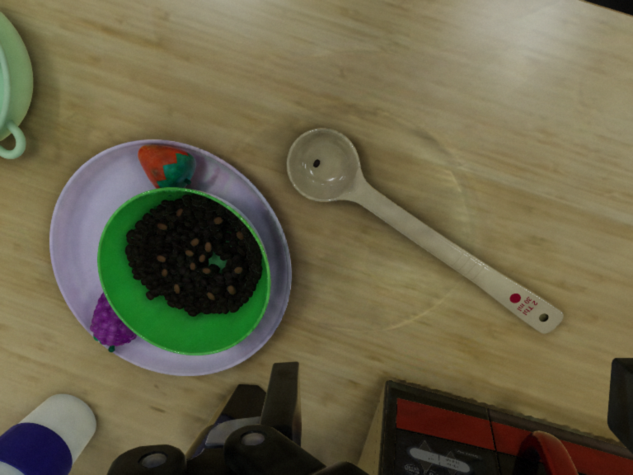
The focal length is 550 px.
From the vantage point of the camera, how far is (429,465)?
0.450m

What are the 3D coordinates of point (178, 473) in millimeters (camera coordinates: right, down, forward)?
(-25, 43, 100)

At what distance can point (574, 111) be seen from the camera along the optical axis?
459 millimetres

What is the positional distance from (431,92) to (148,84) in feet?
0.836

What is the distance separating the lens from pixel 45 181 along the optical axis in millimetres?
552

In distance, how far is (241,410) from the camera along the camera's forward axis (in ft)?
1.782

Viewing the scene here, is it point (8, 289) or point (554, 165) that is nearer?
point (554, 165)

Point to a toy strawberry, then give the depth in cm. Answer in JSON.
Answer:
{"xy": [161, 167], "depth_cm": 48.0}

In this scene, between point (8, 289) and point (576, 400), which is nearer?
point (576, 400)

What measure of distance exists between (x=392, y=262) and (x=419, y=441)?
0.160 m

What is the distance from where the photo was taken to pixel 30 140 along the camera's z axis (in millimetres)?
540

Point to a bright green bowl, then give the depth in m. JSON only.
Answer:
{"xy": [139, 290], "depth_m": 0.533}

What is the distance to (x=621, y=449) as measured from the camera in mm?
527

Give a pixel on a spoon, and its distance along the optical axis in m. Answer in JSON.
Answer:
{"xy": [322, 143], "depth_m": 0.495}

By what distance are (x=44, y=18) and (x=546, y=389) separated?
0.588 meters

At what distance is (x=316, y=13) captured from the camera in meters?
0.464

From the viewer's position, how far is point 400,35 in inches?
18.11

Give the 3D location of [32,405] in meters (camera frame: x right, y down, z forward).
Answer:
(-0.333, 0.197, 0.647)

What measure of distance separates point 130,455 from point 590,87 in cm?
46.3

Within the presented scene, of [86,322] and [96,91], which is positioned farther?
[86,322]
